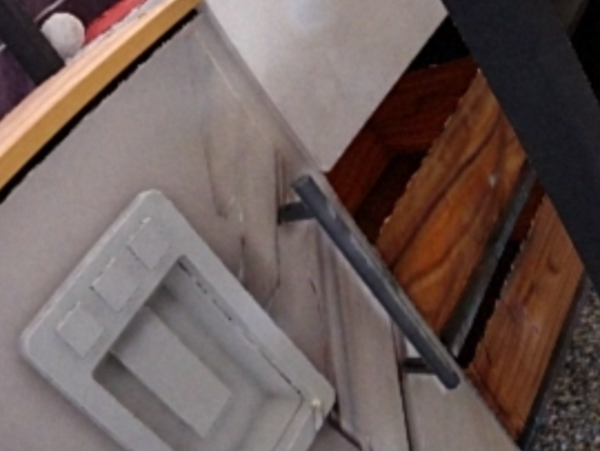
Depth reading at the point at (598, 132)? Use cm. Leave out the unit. 35.0
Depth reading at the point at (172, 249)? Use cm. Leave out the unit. 39.8
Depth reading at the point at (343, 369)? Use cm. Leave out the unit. 50.0
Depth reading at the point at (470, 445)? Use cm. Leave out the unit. 59.2
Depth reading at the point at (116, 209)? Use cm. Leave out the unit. 39.3
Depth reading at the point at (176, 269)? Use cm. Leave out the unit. 42.1
